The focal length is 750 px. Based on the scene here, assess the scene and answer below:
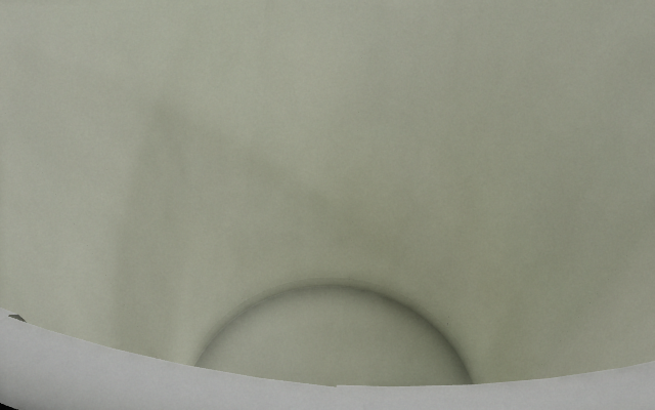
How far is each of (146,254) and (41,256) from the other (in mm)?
30

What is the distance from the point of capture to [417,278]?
144 mm

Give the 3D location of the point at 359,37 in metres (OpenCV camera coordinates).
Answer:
(0.005, -0.025, 0.109)

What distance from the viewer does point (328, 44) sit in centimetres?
11.0

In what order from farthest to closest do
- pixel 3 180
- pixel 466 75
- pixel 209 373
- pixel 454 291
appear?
pixel 454 291 → pixel 466 75 → pixel 3 180 → pixel 209 373

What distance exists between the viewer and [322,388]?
0.082 ft

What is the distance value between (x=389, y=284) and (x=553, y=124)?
0.198ft

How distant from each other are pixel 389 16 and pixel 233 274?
0.197 ft

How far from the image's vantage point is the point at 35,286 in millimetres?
85

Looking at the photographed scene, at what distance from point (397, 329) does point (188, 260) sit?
4.5cm

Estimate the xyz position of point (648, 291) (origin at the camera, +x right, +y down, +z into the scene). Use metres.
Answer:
(0.033, 0.009, 0.077)

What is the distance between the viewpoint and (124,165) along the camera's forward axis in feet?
0.346

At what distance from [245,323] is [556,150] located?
0.248 ft

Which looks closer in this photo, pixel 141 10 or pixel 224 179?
pixel 141 10

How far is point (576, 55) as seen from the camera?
91 millimetres

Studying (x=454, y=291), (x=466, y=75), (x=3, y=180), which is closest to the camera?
(x=3, y=180)

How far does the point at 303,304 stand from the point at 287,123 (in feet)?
0.151

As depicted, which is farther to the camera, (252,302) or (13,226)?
(252,302)

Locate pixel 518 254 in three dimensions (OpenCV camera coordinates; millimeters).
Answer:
(30, 8, 116)

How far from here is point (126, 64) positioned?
0.098 meters

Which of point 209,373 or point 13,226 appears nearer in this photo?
point 209,373

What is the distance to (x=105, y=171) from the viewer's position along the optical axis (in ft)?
0.336

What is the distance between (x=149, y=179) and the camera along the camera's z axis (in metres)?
0.112
